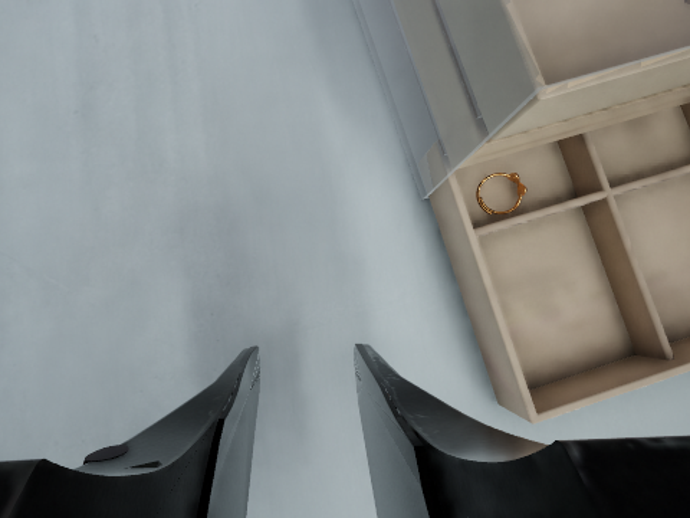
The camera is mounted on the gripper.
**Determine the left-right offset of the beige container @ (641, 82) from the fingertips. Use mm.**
It comes to 109 millimetres right.

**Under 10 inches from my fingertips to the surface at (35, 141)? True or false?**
true

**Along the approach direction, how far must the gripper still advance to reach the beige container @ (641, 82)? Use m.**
That'd be 0.044 metres.

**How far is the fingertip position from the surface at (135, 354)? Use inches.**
It measures 4.1 inches.

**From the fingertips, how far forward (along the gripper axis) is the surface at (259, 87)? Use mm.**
It's 141 millimetres.

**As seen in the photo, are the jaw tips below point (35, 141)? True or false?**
True.

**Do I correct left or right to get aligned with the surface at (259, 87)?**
The surface at (259, 87)? left.

